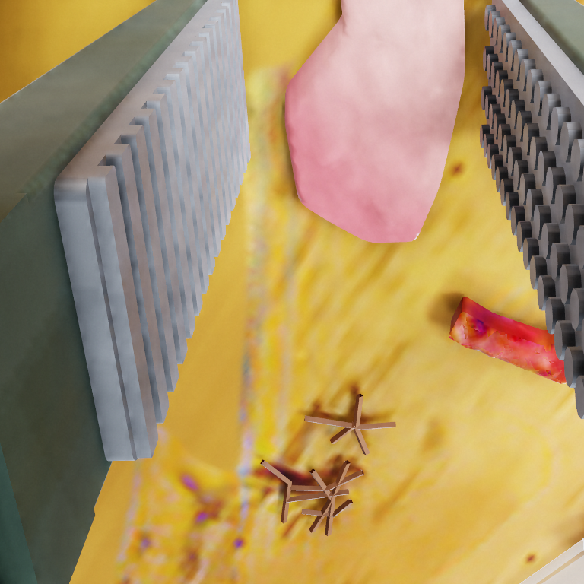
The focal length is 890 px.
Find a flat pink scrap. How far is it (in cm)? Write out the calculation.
Position in the image: (405, 61)
Endpoints: (285, 121), (455, 121)
Span in the image = 455 - 285 = 170 px
Real span ~ 2.4 cm
Distance = focal length * real span / span in the image = 890 * 2.4 / 170 = 12.6 cm
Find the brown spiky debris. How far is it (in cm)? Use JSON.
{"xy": [331, 500], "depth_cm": 16.1}
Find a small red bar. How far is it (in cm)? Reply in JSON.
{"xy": [522, 343], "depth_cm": 14.2}
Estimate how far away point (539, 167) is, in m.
0.079
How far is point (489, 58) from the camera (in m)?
0.110
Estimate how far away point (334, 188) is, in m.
0.129
